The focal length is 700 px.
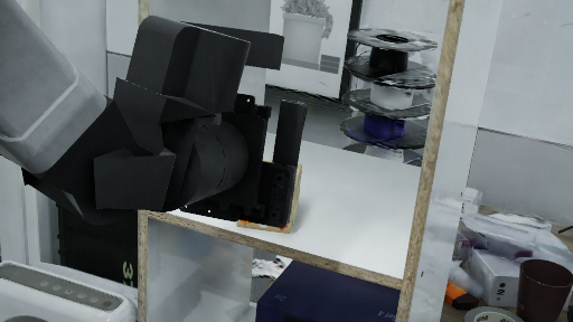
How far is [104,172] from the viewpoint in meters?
0.38

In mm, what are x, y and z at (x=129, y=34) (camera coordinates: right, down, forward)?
(-455, -367, 2035)

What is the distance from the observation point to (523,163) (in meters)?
1.70

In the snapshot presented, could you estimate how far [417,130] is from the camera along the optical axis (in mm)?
1612

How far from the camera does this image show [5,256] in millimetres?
2048

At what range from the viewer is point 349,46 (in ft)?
5.73

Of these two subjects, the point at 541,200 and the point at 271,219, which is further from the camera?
the point at 541,200

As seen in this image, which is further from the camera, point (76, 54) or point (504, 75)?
point (76, 54)

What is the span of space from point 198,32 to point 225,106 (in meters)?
0.05

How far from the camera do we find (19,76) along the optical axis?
340 millimetres

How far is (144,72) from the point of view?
43.0cm

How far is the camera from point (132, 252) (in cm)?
194.8

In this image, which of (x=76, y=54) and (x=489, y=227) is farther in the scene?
(x=76, y=54)

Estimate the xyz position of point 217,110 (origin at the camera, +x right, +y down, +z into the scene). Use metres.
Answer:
(-0.044, -0.032, 0.445)

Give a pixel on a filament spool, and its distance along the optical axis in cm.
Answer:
[405, 105], 152.0 cm

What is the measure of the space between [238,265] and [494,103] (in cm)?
89.1

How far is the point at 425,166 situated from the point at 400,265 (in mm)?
121

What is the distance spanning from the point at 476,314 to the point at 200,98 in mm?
924

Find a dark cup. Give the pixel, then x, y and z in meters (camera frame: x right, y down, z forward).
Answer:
[553, 284], at (0.471, 0.218, 1.242)
